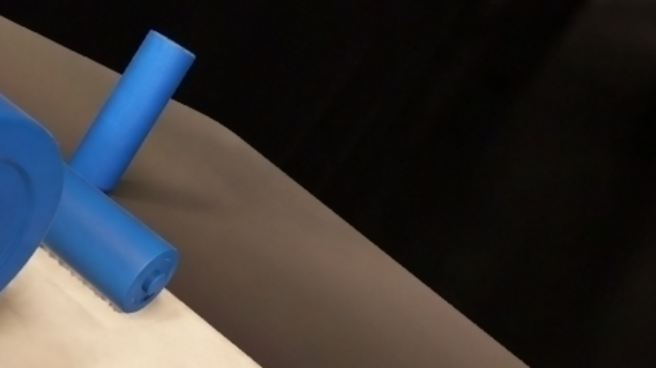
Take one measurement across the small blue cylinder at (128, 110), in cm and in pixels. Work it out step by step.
Real span ≈ 1.5 cm
Edges: (108, 98), (152, 125)
Apparent span = √((152 - 108)² + (125 - 98)²) = 52 px
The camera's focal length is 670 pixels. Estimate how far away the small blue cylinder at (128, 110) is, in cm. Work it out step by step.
Distance = focal length × real span / apparent span = 670 × 1.5 / 52 = 19.3 cm
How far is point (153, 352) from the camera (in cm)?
11.7
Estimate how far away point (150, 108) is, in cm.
20.1
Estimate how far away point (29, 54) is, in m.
0.343
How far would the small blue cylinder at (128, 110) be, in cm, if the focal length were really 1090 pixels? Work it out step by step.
Distance = focal length × real span / apparent span = 1090 × 1.5 / 52 = 31.4 cm
